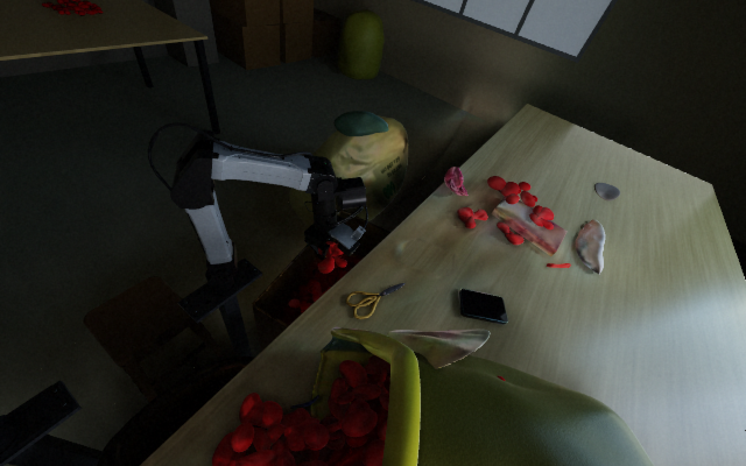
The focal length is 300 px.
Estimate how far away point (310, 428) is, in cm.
56.6
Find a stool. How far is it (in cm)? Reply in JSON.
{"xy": [157, 324], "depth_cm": 106.1}
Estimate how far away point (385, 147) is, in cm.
173.1
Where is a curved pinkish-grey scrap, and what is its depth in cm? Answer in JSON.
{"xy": [592, 254], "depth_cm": 123.2}
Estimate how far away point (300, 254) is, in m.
1.32
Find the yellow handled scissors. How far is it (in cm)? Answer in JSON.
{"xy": [392, 289], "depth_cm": 95.9}
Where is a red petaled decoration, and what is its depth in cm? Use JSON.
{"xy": [364, 421], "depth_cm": 56.7}
